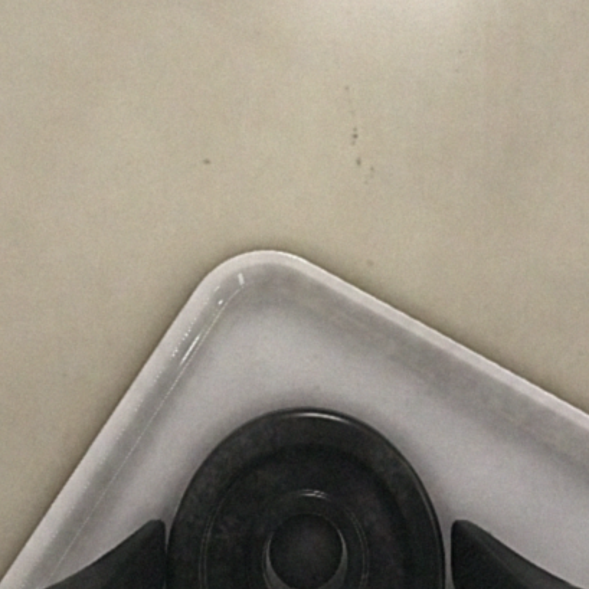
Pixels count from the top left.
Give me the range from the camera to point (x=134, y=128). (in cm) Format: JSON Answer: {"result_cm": 19.7}
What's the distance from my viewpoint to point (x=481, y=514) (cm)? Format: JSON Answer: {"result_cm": 15.9}
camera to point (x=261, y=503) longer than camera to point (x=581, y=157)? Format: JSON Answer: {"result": false}
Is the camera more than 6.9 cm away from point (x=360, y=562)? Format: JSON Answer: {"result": true}
